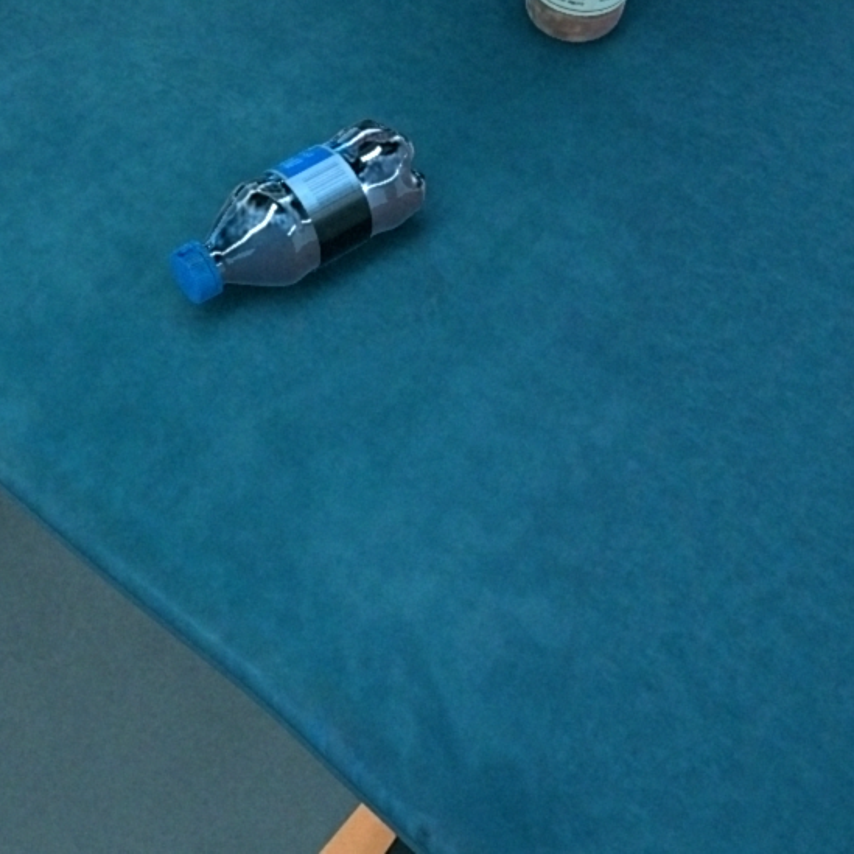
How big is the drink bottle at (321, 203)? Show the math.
Physical size ≈ 12.6 cm
Edges: (214, 261), (415, 153)
Size in the image = √((415 − 214)² + (261 − 153)²) = 228 px
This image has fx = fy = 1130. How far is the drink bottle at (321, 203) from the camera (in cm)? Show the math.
Depth = focal length × physical size ÷ size in the image = 1130 × 12.6 ÷ 228 = 62.4 cm
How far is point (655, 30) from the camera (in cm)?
76.5
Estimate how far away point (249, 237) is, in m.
0.590
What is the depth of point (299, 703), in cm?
51.6
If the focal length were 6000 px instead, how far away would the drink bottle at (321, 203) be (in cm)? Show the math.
Depth = focal length × physical size ÷ size in the image = 6000 × 12.6 ÷ 228 = 331.6 cm
